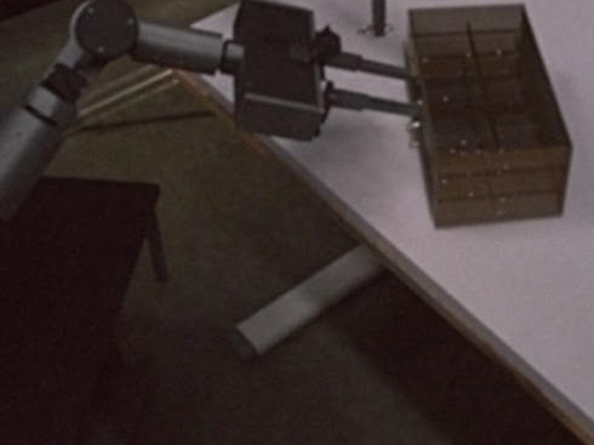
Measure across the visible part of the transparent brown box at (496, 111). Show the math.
True size ≈ 16.2 cm
Endpoints: (409, 120), (559, 105)
Size in the image = √((559 - 409)² + (120 - 105)²) = 151 px
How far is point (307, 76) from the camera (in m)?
1.089
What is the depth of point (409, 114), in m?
1.140
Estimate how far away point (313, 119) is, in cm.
106.2
